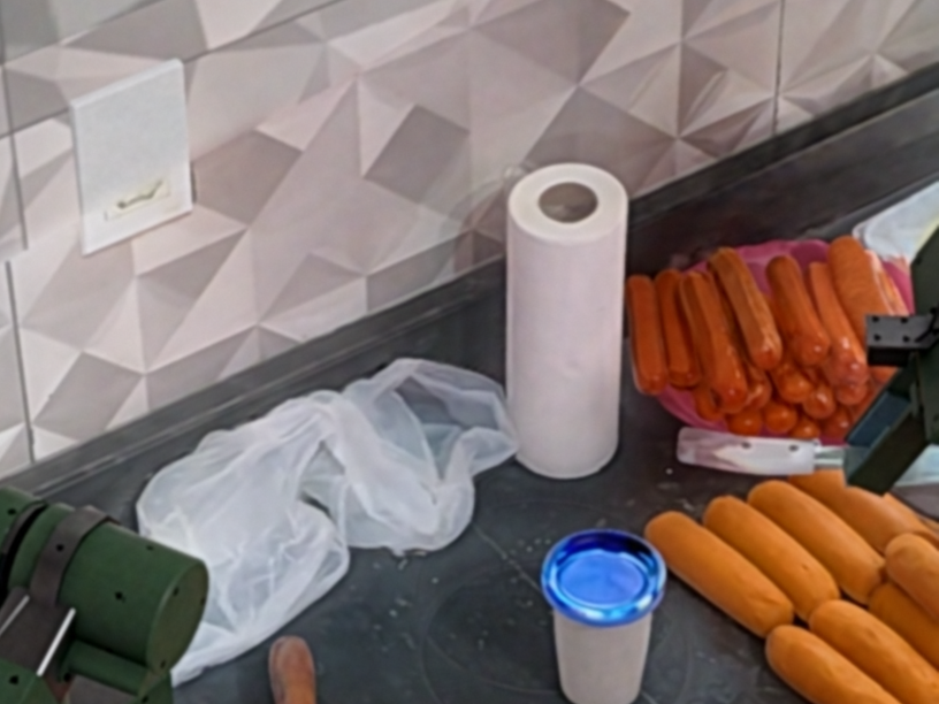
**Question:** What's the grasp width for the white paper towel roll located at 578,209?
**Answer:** Close to 7 cm.

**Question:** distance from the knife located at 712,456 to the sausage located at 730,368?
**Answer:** Somewhere around 26 cm.

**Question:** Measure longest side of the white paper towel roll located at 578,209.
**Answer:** around 22 cm

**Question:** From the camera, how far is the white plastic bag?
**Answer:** About 212 cm from the camera.

